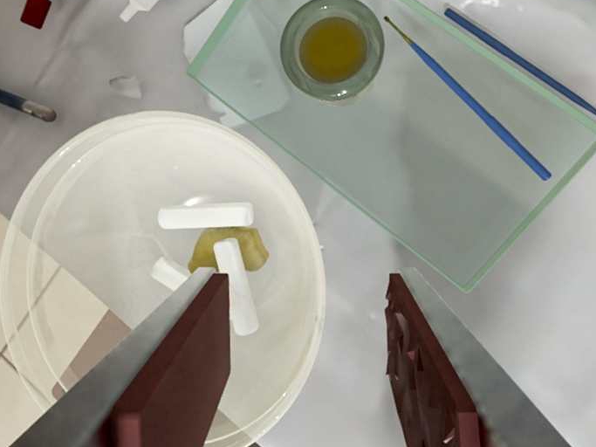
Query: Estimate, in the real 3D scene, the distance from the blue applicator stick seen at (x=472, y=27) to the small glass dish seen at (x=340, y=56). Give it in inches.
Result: 2.4
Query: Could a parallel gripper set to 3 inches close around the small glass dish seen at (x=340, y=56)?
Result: yes
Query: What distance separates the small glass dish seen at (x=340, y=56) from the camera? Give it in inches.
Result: 5.9
